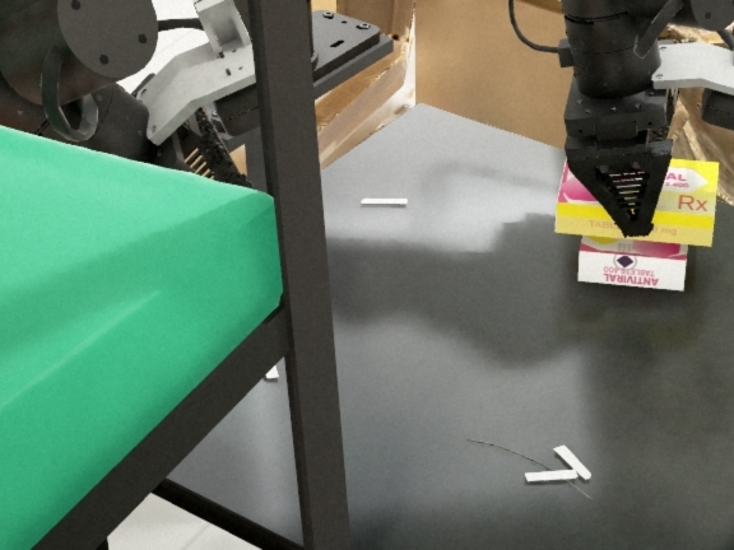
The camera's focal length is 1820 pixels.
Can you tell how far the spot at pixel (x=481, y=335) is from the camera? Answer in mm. 1195mm
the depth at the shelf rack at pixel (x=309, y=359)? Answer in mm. 768mm
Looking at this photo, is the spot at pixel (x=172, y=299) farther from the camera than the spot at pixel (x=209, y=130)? no
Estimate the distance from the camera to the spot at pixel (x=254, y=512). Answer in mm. 1055mm
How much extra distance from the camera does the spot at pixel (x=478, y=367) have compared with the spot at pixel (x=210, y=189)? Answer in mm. 414mm
